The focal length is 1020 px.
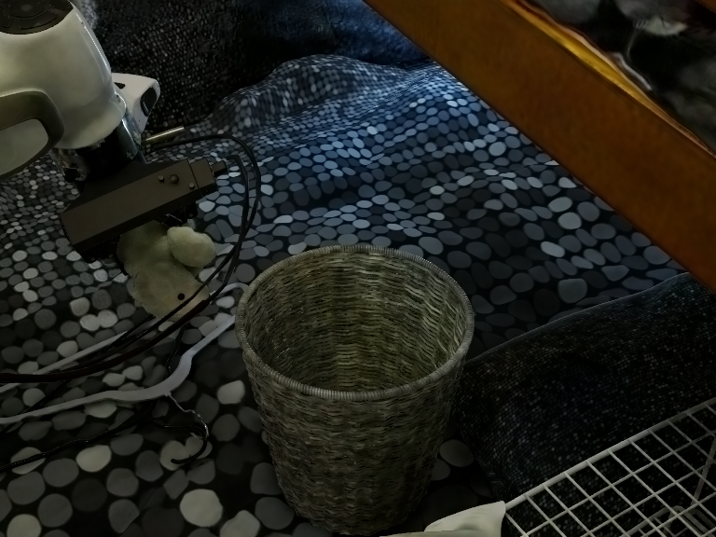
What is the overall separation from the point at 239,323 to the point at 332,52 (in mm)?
994

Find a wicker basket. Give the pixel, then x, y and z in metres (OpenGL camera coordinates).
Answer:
[333,481], at (-0.029, -0.247, -1.189)

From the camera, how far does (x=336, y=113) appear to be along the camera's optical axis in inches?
76.32

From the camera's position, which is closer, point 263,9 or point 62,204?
point 62,204

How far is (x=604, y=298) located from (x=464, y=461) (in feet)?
1.265

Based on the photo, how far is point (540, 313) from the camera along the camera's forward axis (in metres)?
1.622

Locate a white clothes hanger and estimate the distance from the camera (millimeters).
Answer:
(119, 395), 1366 millimeters

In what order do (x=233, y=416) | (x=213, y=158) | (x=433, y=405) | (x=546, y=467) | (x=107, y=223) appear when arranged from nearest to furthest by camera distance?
(x=107, y=223), (x=433, y=405), (x=546, y=467), (x=233, y=416), (x=213, y=158)

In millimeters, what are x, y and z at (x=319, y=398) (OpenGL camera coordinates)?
(-41, -138, -1090)

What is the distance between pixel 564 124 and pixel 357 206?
967 mm

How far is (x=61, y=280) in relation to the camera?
4.910 ft

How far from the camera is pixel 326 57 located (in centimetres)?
200.4

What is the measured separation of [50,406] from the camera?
1.351 metres

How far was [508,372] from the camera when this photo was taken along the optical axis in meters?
1.374

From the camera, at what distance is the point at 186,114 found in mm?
1824

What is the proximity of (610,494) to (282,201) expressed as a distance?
743mm

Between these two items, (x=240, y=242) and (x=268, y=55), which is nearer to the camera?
(x=240, y=242)

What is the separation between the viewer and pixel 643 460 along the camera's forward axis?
4.183ft

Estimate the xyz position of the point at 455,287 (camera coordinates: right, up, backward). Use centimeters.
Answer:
(11.7, -2.3, -123.2)
